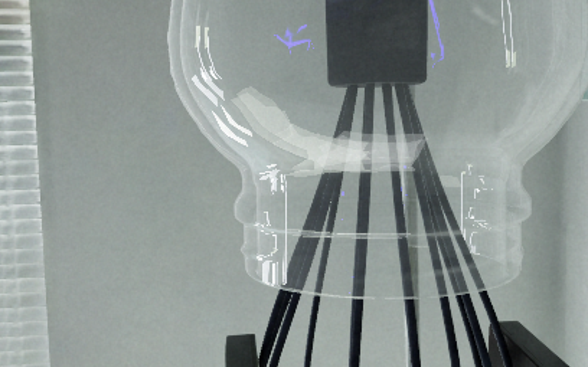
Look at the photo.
1. Tell me the distance from the viewpoint to the black whisk located at [482, 350].
136mm.
2. Tell me the distance from the viewpoint to the spot at pixel [58, 314].
909mm.
3. Tell me the distance from the viewpoint to the spot at pixel [107, 62].
892mm.
4. Tell me the distance from the viewpoint to the spot at pixel [127, 171].
907mm.
